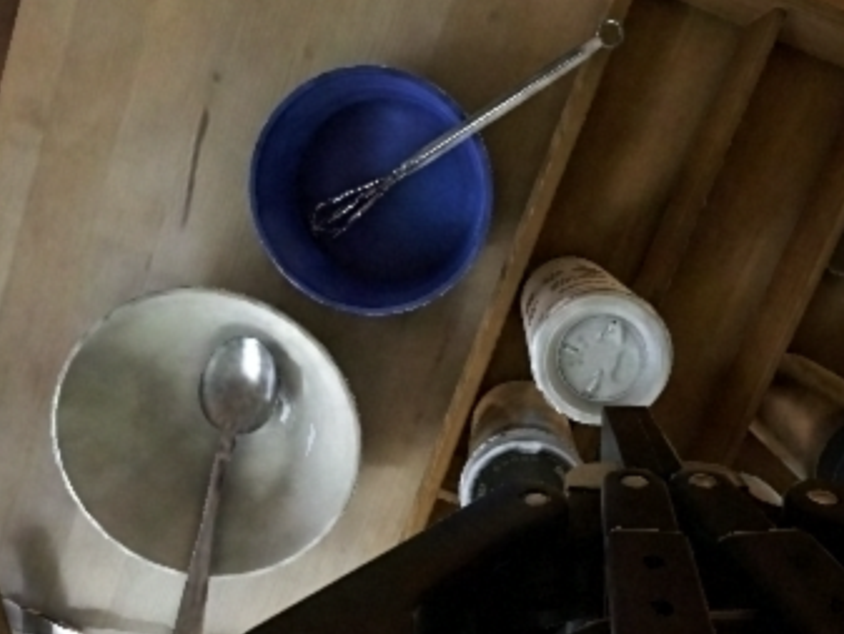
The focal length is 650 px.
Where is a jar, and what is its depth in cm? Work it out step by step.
Pixel: (815, 404)
Opposite edges: (791, 468), (842, 378)
Size in pixels = √((842 − 791)² + (468 − 378)²) = 103 px
Actual size ≈ 4.6 cm
Distance from the camera = focal length × actual size ÷ size in pixels = 650 × 4.6 ÷ 103 = 29.0 cm
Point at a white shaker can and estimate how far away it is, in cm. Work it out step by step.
Pixel: (589, 329)
Opposite edges: (528, 349), (663, 323)
Size in pixels = √((663 − 528)² + (349 − 323)²) = 137 px
Actual size ≈ 4.7 cm
Distance from the camera = focal length × actual size ÷ size in pixels = 650 × 4.7 ÷ 137 = 22.3 cm
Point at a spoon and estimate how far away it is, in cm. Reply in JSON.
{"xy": [241, 387], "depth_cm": 33.5}
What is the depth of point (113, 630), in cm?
37.6
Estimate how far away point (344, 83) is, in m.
0.288
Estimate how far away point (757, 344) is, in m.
0.318
